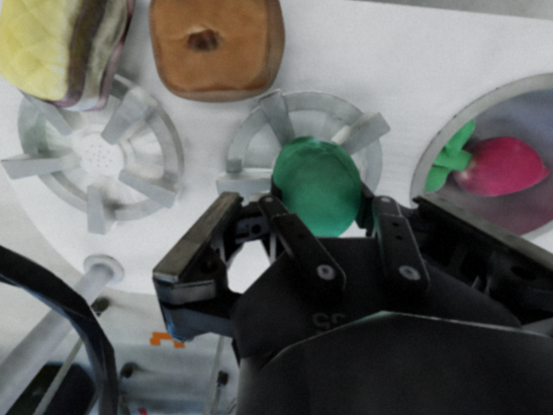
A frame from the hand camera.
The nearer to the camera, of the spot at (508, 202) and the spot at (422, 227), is the spot at (422, 227).
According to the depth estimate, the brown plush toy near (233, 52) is 0.106 meters from the camera.
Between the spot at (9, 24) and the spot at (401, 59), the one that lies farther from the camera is the spot at (401, 59).
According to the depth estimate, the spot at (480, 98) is 0.175 meters from the camera.
